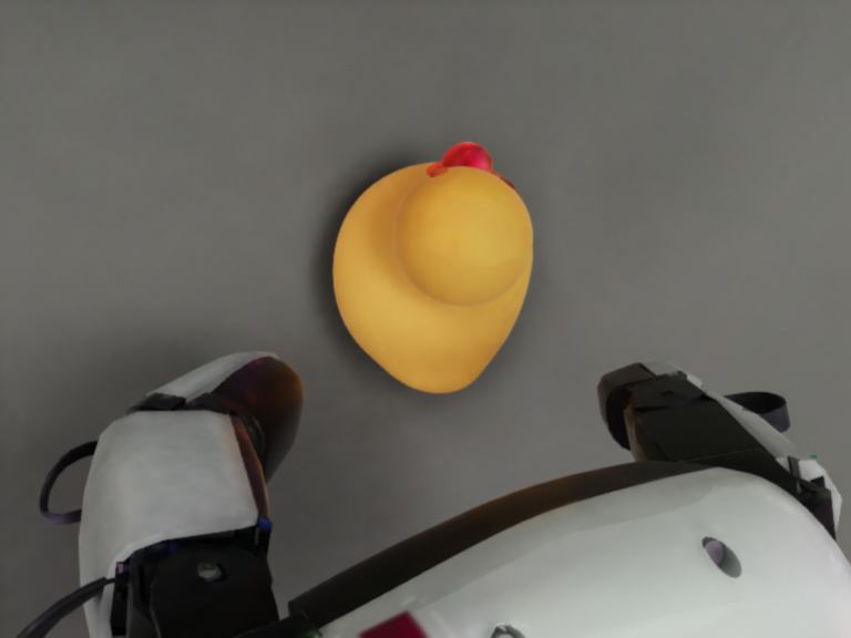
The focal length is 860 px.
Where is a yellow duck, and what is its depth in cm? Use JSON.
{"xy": [439, 298], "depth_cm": 24.2}
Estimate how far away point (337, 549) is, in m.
0.30
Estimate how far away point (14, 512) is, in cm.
27.8
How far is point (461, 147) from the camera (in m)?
0.24
